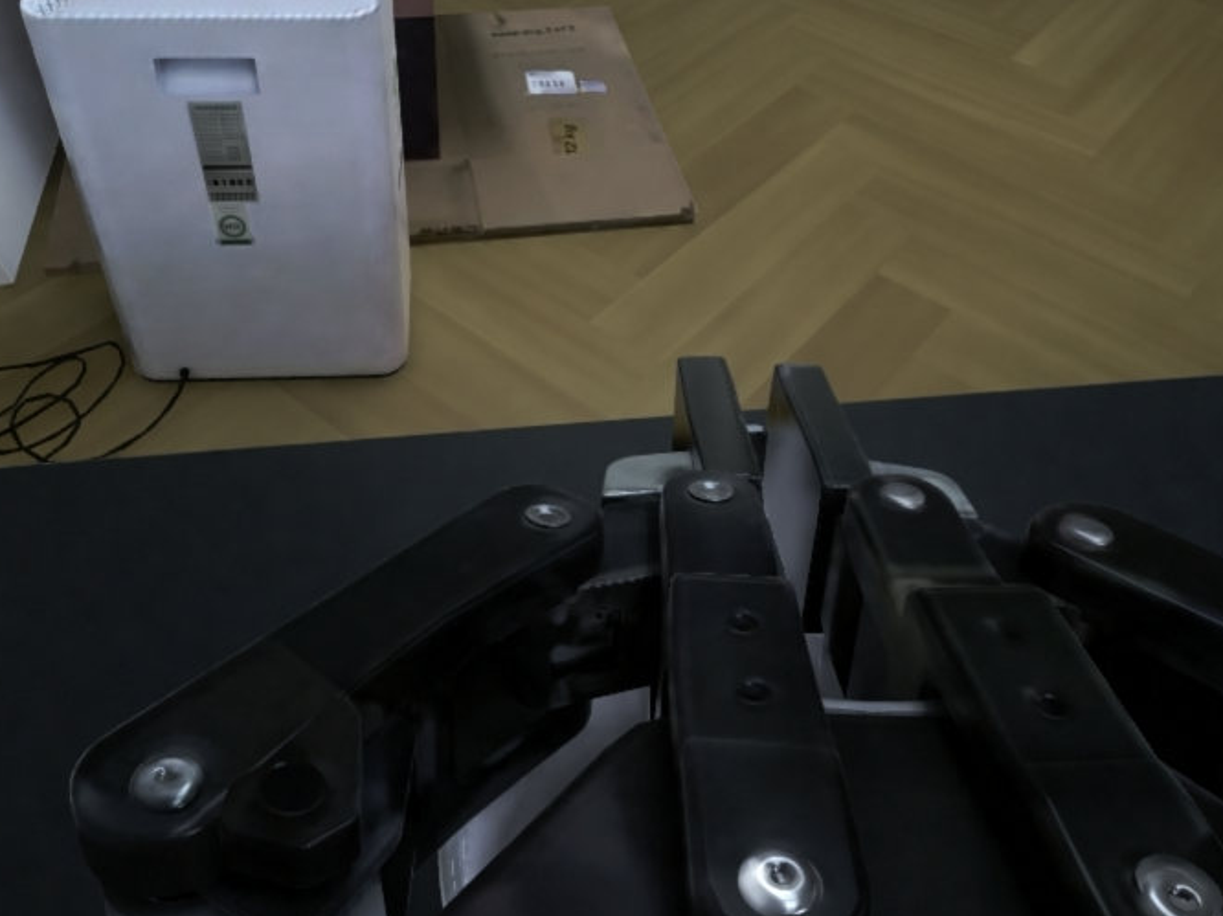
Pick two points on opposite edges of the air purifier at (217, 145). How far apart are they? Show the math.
Physical span ≈ 34.8 cm
Endpoints: (68, 156), (402, 133)
Span in the image = √((402 - 68)² + (156 - 133)²) = 335 px
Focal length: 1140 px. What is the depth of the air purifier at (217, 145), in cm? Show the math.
Distance = focal length × physical span / span in the image = 1140 × 34.8 / 335 = 118.4 cm
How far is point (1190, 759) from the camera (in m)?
0.120
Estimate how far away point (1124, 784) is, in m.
0.082
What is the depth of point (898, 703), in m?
0.101
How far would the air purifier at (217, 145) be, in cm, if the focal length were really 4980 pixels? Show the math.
Distance = focal length × physical span / span in the image = 4980 × 34.8 / 335 = 517.3 cm
